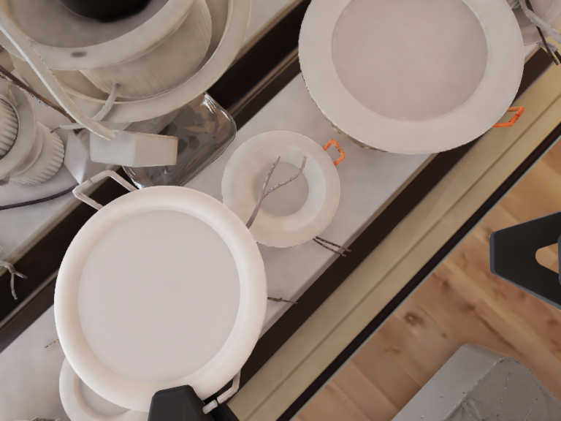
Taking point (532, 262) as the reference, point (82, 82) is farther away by eighteen centimetres.
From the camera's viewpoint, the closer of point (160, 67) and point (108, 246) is point (108, 246).
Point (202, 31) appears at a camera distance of twenty-eight centimetres.
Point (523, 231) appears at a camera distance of twelve centimetres.
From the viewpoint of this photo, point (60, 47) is twenty-three centimetres away.
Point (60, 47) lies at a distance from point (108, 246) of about seventeen centimetres.
